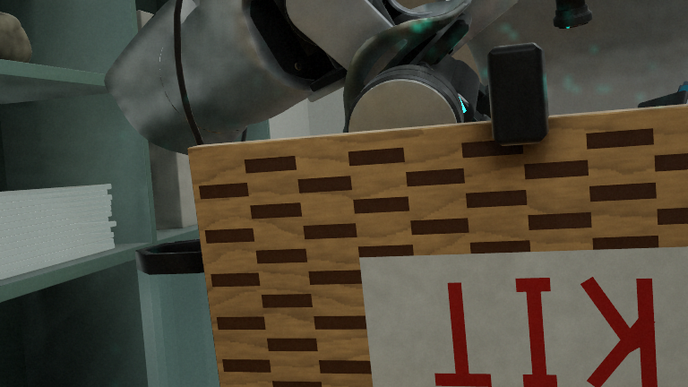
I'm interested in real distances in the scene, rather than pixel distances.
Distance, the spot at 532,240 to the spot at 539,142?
0.023 m

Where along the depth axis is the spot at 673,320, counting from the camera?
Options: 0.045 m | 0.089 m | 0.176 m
0.176 m

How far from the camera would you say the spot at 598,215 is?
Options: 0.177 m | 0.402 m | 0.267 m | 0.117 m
0.177 m

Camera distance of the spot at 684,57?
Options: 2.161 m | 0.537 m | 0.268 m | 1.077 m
0.537 m

